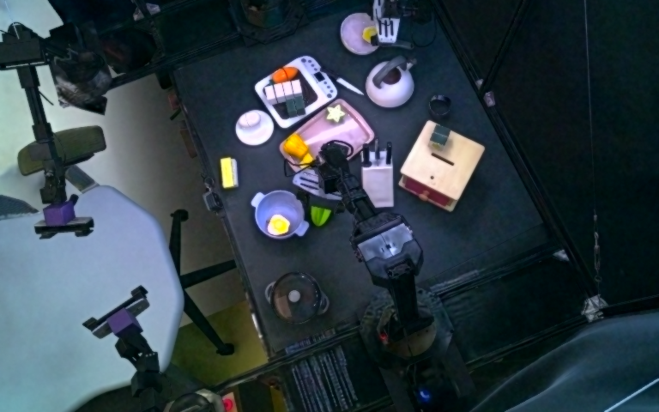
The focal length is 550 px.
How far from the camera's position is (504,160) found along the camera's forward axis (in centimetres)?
140.6

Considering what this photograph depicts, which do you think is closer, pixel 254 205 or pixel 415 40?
pixel 254 205

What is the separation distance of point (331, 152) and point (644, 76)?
22.74 inches

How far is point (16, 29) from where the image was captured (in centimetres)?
114.6

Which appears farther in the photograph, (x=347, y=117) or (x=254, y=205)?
(x=347, y=117)

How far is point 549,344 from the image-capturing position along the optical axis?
141.1cm

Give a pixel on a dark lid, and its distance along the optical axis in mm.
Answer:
(286,300), 1275 mm

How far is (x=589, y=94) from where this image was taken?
981 millimetres

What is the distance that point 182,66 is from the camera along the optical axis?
60.32 inches

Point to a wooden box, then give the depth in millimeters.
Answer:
[456, 161], 1296 millimeters

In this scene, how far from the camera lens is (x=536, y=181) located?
1.381 m

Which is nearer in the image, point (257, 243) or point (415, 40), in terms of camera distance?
point (257, 243)

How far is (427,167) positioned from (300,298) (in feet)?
1.387

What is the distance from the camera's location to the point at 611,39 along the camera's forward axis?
0.885 metres

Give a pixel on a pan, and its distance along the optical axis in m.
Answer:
(353, 44), 1.500 m

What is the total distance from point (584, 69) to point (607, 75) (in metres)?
0.063

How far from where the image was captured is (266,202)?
4.553 feet

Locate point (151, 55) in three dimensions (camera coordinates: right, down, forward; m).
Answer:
(-0.583, -0.493, 1.814)

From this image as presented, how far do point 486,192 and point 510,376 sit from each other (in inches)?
17.35

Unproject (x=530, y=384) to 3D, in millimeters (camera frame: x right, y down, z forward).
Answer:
(360, 320, 991)
